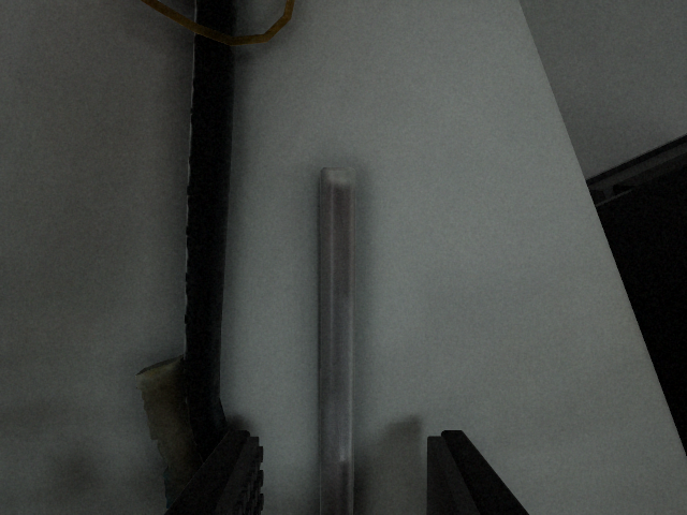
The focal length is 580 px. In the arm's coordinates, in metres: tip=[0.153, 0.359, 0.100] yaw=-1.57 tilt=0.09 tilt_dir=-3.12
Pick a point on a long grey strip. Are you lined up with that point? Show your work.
Long grey strip: pixel (333, 252)
Spot straight below the gripper: (345, 437)
Offset right in the image ~ -0.003 m
Offset up in the image ~ 0.045 m
Image right, in the arm's axes = (cos(yaw), sin(yaw)) = (cos(-1.57), sin(-1.57)) = (0.001, -1.000)
Image up, in the arm's axes = (-sin(yaw), cos(yaw)) = (1.000, 0.001)
Move = offset right * image right + offset up * image up = -0.003 * (0.001, -1.000) + 0.045 * (1.000, 0.001) = (0.045, 0.003) m
Target = tip + move = (0.153, 0.359) + (0.045, 0.003) = (0.198, 0.362) m
Distance to move = sqrt(0.045**2 + 0.003**2) = 0.045 m
Lined up (within 0.02 m)? 0.045 >= 0.02, so no
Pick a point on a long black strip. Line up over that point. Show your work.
Long black strip: pixel (206, 223)
Spot straight below the gripper: (345, 437)
Offset right in the image ~ -0.031 m
Offset up in the image ~ 0.051 m
Image right, in the arm's axes = (cos(yaw), sin(yaw)) = (cos(-1.57), sin(-1.57)) = (0.001, -1.000)
Image up, in the arm's axes = (-sin(yaw), cos(yaw)) = (1.000, 0.001)
Move = offset right * image right + offset up * image up = -0.031 * (0.001, -1.000) + 0.051 * (1.000, 0.001) = (0.051, 0.031) m
Target = tip + move = (0.153, 0.359) + (0.051, 0.031) = (0.204, 0.390) m
Distance to move = sqrt(0.051**2 + 0.031**2) = 0.060 m
Lined up before the move (within 0.02 m)? 0.060 >= 0.02, so no
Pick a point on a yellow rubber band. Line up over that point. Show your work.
Yellow rubber band: pixel (287, 17)
Spot straight below the gripper: (345, 437)
Offset right in the image ~ -0.013 m
Offset up in the image ~ 0.097 m
Image right, in the arm's axes = (cos(yaw), sin(yaw)) = (cos(-1.57), sin(-1.57)) = (0.001, -1.000)
Image up, in the arm's axes = (-sin(yaw), cos(yaw)) = (1.000, 0.001)
Move = offset right * image right + offset up * image up = -0.013 * (0.001, -1.000) + 0.097 * (1.000, 0.001) = (0.097, 0.013) m
Target = tip + move = (0.153, 0.359) + (0.097, 0.013) = (0.250, 0.372) m
Distance to move = sqrt(0.097**2 + 0.013**2) = 0.098 m
Lined up before the move (within 0.02 m)? 0.098 >= 0.02, so no
